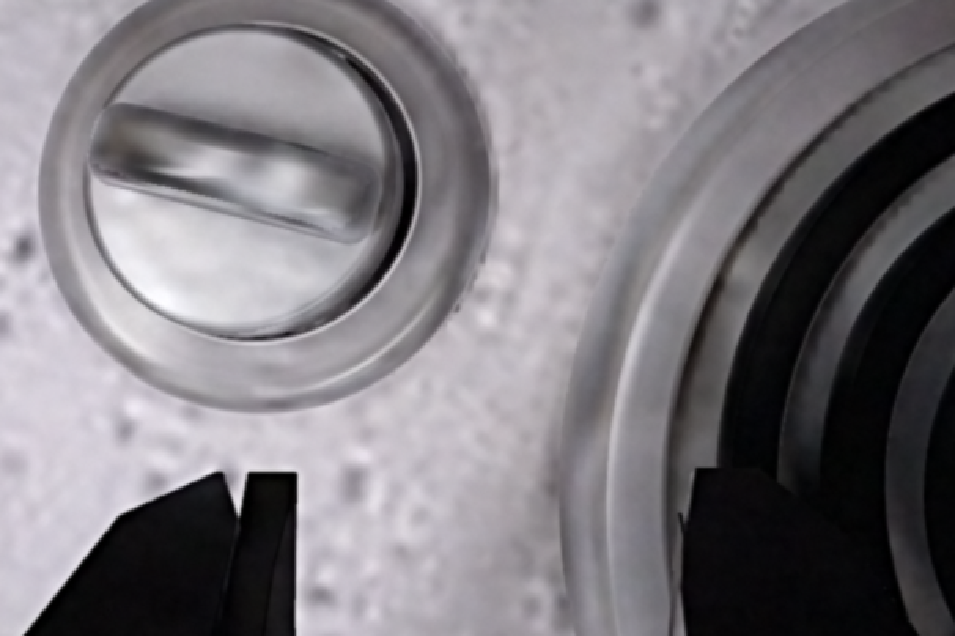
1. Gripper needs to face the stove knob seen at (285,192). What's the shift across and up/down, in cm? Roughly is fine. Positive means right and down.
(-2, -1)
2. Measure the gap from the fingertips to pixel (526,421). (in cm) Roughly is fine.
5
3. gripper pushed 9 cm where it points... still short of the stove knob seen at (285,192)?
no
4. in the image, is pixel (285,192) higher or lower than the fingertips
higher
